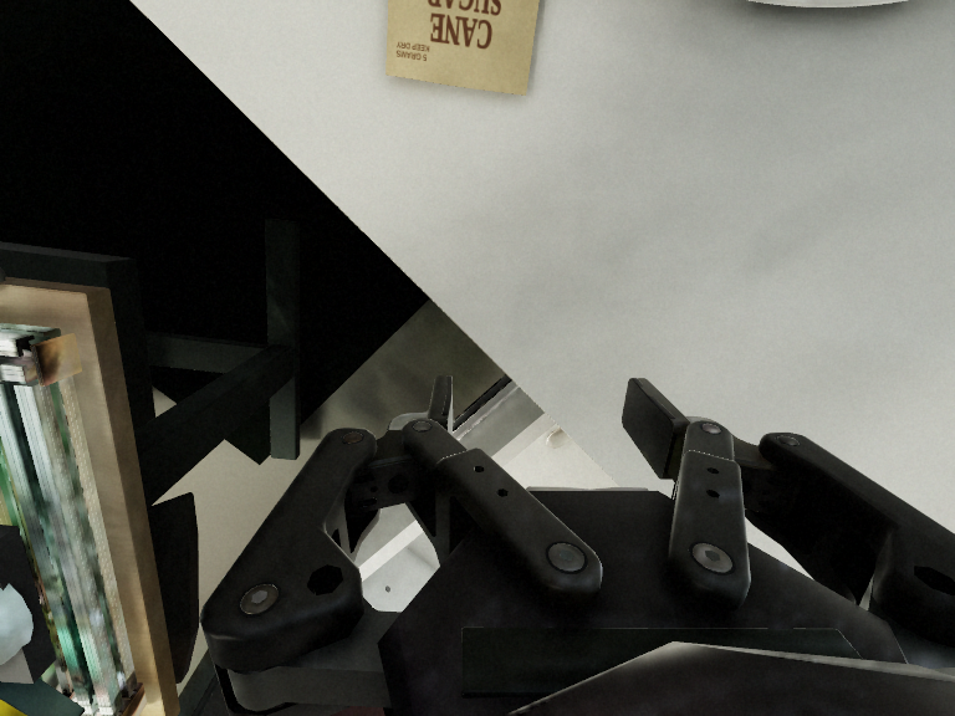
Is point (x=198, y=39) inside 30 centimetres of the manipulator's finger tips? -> yes
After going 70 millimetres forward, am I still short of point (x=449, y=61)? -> no
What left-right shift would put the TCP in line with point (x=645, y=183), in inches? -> right by 2 inches
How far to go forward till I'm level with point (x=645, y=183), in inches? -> about 2 inches
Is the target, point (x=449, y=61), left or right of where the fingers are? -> left
